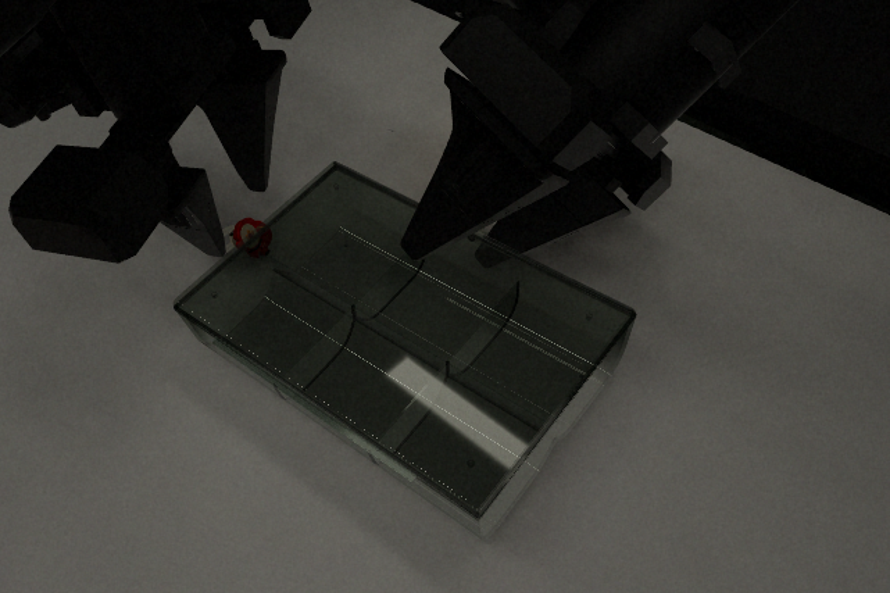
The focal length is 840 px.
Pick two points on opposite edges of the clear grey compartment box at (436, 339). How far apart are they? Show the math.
True size ~ 18.1 cm
Edge pixels: (266, 219), (569, 433)
Apparent size = sqrt((569 - 266)**2 + (433 - 219)**2) = 371 px
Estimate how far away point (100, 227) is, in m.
0.337
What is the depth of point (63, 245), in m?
0.357
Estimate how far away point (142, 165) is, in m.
0.351
